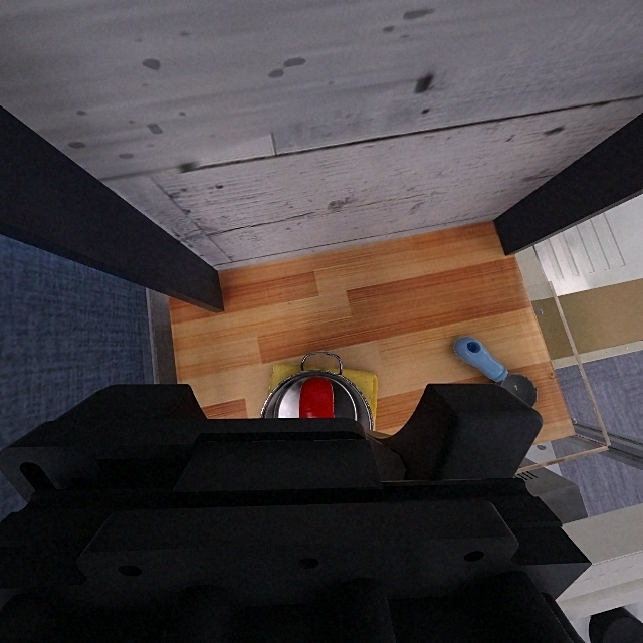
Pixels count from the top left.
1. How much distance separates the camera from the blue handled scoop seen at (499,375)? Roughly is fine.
20 cm
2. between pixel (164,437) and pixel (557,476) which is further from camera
Pixel (557,476)
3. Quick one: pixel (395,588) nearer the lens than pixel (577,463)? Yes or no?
Yes
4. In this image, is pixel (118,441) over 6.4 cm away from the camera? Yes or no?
No
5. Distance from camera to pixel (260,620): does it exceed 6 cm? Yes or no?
No
